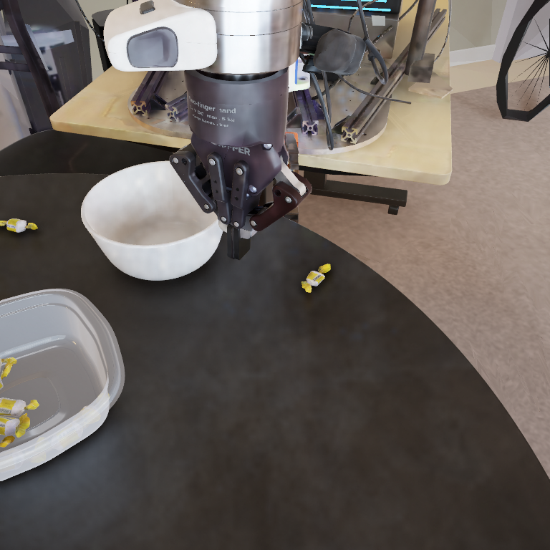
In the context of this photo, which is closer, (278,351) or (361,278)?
(278,351)

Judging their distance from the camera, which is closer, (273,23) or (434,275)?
(273,23)

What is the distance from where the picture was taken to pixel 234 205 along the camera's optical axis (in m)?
0.420

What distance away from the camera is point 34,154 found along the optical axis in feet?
4.371

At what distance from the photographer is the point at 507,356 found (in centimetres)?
143.3

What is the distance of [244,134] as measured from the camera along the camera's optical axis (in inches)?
14.15

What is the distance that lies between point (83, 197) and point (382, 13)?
0.748 metres

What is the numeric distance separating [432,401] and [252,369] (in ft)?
0.550

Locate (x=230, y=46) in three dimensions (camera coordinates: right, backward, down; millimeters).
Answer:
(-27, -313, -141)

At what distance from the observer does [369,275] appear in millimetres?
583

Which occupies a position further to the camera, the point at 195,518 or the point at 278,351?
the point at 278,351

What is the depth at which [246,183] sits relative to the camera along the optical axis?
403mm

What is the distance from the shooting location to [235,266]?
1.948ft

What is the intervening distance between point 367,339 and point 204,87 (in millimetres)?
293

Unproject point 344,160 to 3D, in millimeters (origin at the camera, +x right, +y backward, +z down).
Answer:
(108, -795, -178)

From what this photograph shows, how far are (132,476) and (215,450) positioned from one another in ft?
0.224

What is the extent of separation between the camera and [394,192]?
6.211 feet

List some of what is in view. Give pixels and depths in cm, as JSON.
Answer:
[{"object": "sweet", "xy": [9, 405], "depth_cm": 44.1}]
